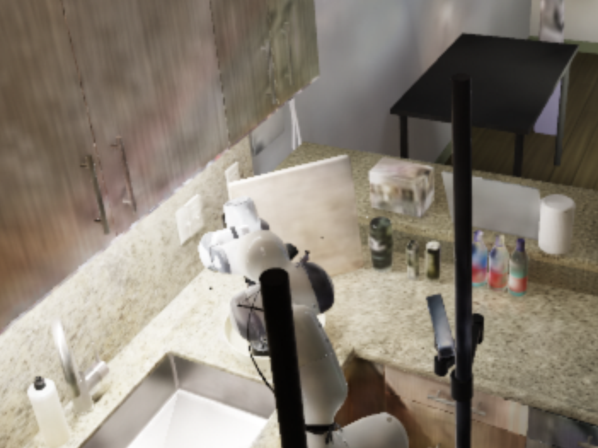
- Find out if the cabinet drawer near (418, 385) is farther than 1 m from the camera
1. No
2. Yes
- 2
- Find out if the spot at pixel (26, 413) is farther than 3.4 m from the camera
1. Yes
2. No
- 2
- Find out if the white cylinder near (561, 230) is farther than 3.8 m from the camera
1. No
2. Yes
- 1
